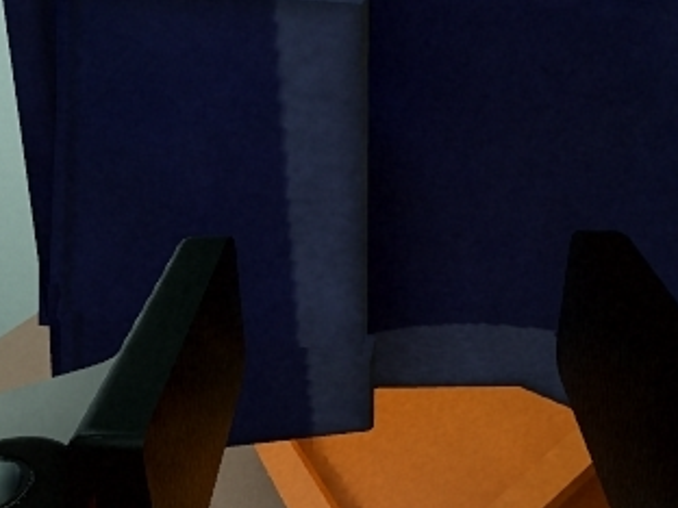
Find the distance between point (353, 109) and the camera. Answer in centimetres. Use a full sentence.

Relative to the camera, point (353, 109) sits at a depth of 12.2 cm.

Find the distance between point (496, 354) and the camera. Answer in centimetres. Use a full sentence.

Relative to the camera, point (496, 354) sits at a depth of 21.3 cm.

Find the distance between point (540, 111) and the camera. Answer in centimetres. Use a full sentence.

Relative to the camera, point (540, 111) sits at a depth of 16.8 cm.

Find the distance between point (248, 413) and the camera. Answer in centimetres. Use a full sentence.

Relative to the camera, point (248, 413) sits at a depth of 15.8 cm.

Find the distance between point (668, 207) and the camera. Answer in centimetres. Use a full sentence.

Relative to the camera, point (668, 207) sits at a depth of 18.1 cm.

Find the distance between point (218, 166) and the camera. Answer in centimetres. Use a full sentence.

Relative to the camera, point (218, 166) sits at a depth of 12.7 cm.

